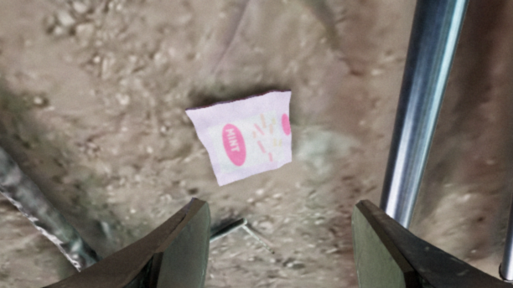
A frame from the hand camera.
distance, fingertips to the mint sachet at (248, 123): 4 in.
range to the rough rod at (52, 222) from gripper tips: 7 in.
fingertip distance (point (331, 104)): 4 in.
point (39, 129) depth along approach from the jaw tips: 3 in.
